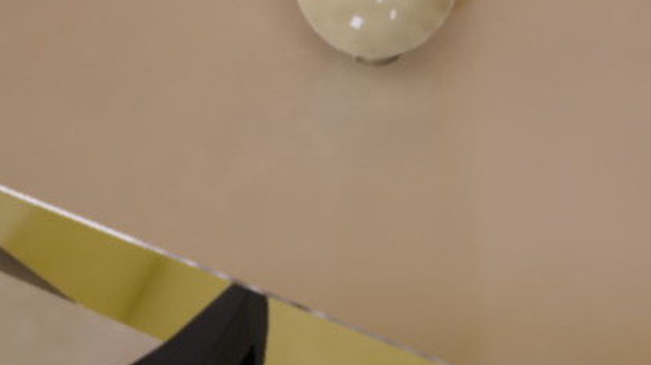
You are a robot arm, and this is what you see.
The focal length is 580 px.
Find the distance between the point at 72,68 and the camera.
Answer:
8.1cm
Which is nearest the camera out of the point at 642,91 and the point at 121,364?
Answer:
the point at 642,91
The point at 488,271 — depth?
Answer:
6.1cm
What distance is the point at 24,342 from the camera at?
Answer:
14.8cm
Is the point at 463,71 nearer than 10cm to the camera or not?
Answer:
yes
Taking 3cm as the threshold, is the point at 334,90 beyond it from the camera?
Answer:
yes
